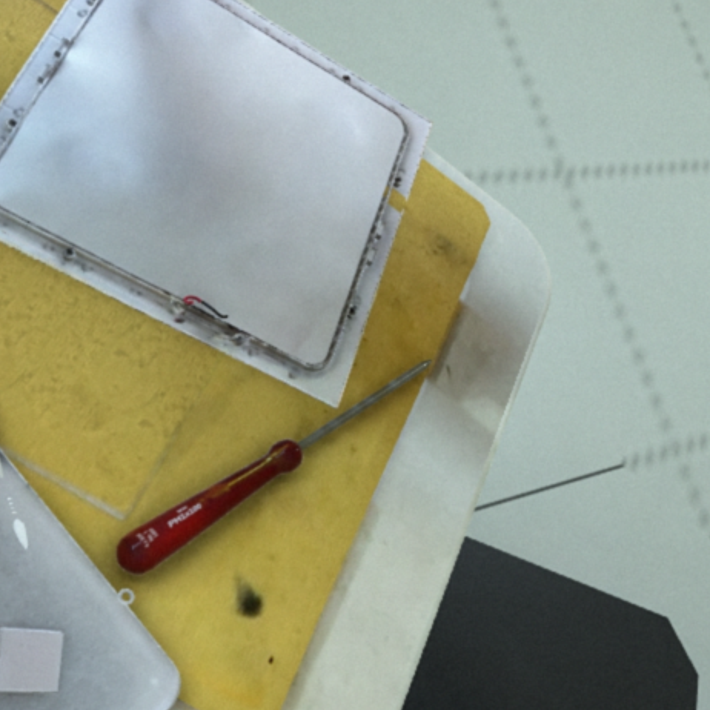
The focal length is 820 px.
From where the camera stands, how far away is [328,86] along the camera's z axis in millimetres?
516

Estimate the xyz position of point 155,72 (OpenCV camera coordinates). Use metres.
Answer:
(-0.110, -0.154, 0.463)

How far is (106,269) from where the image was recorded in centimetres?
40.9

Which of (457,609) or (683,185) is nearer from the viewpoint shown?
(457,609)

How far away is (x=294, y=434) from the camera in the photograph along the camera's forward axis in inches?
16.62

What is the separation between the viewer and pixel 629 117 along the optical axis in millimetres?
1889

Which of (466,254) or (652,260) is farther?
(652,260)

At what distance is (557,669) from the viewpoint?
1001 mm

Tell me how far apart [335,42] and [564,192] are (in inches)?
21.23

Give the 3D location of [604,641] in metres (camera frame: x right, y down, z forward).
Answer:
(0.326, 0.374, 1.048)

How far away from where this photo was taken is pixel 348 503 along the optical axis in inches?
16.57

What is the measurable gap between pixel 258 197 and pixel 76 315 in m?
0.126

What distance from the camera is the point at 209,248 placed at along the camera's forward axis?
0.436 m

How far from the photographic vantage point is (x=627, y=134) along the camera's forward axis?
1.865 metres

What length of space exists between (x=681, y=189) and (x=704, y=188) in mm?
79

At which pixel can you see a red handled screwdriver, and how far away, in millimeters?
(132, 552), 346 millimeters

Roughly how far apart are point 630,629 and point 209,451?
866 mm

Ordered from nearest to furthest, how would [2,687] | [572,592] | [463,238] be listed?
1. [2,687]
2. [463,238]
3. [572,592]
